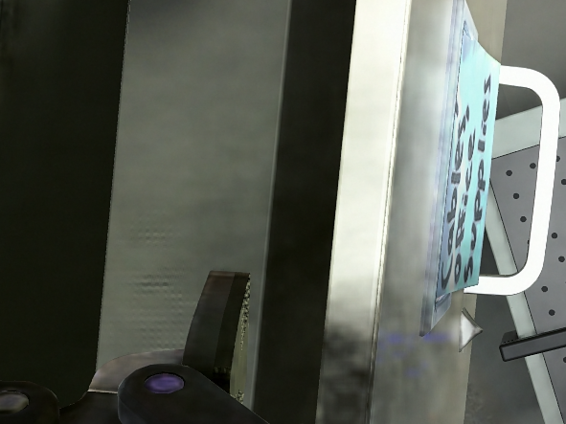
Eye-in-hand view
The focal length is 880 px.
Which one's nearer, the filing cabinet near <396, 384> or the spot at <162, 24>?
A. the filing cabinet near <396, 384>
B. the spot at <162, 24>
A. the filing cabinet near <396, 384>
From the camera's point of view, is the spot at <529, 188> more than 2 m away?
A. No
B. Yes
A. No
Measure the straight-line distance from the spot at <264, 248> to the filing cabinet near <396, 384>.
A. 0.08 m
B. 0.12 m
B. 0.12 m
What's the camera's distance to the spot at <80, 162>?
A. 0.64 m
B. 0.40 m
B. 0.40 m
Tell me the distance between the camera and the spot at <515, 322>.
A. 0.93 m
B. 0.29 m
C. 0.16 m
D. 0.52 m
A. 0.93 m
